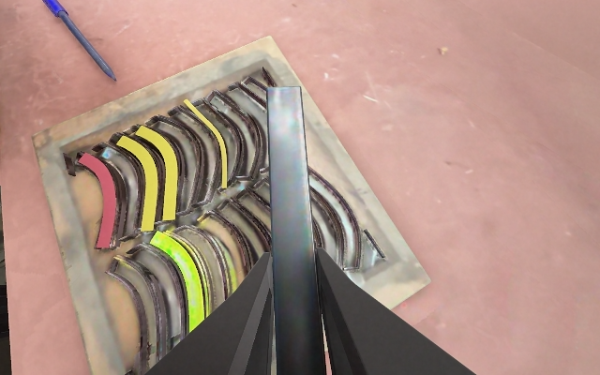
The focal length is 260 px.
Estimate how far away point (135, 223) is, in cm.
19.0
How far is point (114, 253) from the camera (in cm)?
18.9
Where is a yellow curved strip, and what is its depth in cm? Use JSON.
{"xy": [211, 126], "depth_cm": 21.1}
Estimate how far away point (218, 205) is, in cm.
19.9
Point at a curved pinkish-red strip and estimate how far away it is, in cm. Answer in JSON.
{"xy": [111, 213], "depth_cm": 19.0}
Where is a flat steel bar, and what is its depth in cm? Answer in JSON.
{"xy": [295, 289], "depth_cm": 10.9}
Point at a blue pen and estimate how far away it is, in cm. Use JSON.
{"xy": [87, 46], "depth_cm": 25.5}
